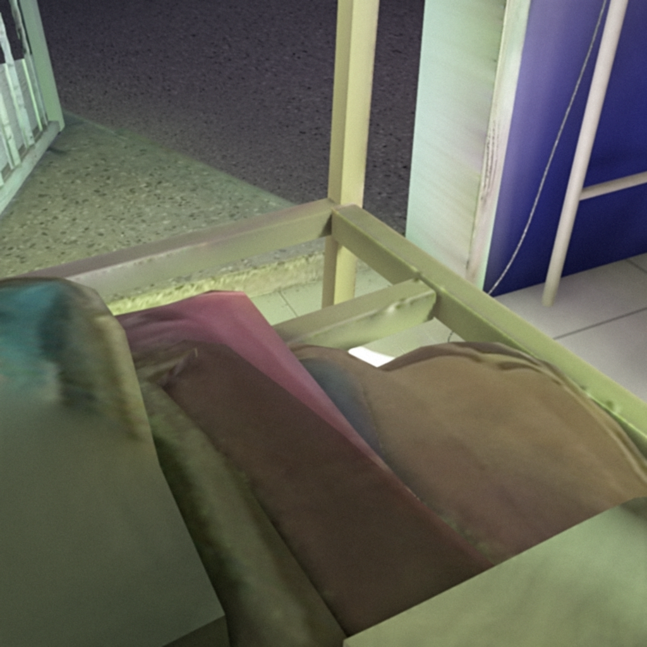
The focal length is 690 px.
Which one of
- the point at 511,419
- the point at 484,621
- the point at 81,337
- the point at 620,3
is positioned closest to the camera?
the point at 484,621

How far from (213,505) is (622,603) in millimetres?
84

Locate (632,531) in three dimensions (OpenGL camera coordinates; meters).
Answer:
(0.055, -0.037, -0.123)

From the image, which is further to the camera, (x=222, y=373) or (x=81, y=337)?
(x=222, y=373)

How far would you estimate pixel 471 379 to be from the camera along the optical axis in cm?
25.5

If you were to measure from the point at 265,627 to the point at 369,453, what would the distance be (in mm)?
68

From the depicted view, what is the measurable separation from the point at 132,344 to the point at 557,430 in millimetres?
146

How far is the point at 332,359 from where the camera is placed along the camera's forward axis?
0.27 meters

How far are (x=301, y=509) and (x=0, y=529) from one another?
0.06 meters

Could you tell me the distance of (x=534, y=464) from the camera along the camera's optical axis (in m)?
0.22

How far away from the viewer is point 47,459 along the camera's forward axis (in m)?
0.15

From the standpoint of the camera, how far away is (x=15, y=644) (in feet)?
0.37

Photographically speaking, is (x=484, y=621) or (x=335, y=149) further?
(x=335, y=149)

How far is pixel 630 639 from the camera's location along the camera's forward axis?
10.7 cm

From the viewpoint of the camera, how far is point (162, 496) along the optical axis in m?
0.14

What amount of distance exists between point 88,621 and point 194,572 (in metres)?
0.02

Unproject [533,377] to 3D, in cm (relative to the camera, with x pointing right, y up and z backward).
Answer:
(7.8, -2.0, -25.7)

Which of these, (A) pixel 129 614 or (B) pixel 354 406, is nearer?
(A) pixel 129 614

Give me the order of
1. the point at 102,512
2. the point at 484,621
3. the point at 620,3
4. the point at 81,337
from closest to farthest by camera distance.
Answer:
the point at 484,621, the point at 102,512, the point at 81,337, the point at 620,3

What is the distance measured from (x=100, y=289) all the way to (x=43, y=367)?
0.18 metres

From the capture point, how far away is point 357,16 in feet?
1.11

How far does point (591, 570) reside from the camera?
4.54 inches

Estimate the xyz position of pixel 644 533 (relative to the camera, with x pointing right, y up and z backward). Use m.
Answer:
(0.058, -0.038, -0.123)
